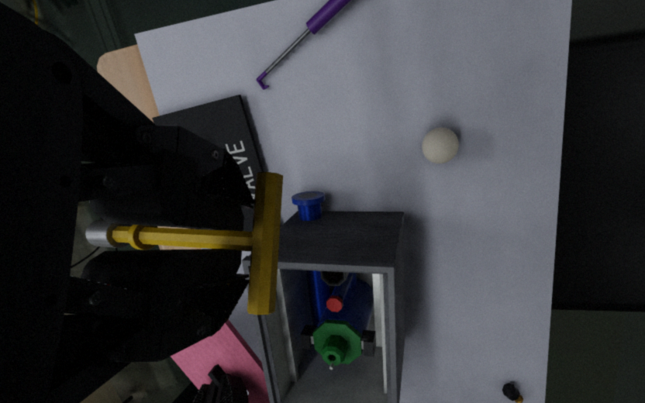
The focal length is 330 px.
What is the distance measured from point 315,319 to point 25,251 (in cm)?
43.1

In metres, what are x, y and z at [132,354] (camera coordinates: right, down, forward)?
(-0.060, 0.049, 0.109)

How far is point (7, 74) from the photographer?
0.063m

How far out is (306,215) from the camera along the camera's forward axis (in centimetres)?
41.6

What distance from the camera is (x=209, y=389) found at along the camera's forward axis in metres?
0.455

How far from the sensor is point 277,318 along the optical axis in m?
0.377

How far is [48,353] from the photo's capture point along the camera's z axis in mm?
70

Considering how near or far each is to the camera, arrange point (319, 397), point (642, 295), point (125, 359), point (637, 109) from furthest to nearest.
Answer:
point (642, 295) → point (637, 109) → point (319, 397) → point (125, 359)

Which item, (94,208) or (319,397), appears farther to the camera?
(319,397)

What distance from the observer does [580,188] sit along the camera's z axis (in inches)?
24.04

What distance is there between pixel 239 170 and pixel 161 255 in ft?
0.216

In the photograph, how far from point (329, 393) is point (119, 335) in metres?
0.345

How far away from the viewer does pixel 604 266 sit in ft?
2.092

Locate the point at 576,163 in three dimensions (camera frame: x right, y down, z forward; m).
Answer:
(0.494, -0.074, 0.601)

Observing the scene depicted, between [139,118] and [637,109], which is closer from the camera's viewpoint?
[139,118]

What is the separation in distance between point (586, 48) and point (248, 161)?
0.611m

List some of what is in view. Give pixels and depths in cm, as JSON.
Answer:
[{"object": "green flanged fitting", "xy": [345, 337], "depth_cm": 37.5}, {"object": "grey box", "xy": [363, 281], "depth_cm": 45.9}, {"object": "hook", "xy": [328, 11], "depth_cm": 36.1}, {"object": "table tennis ball", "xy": [442, 140], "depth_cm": 34.3}]

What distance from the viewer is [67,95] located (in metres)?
0.074
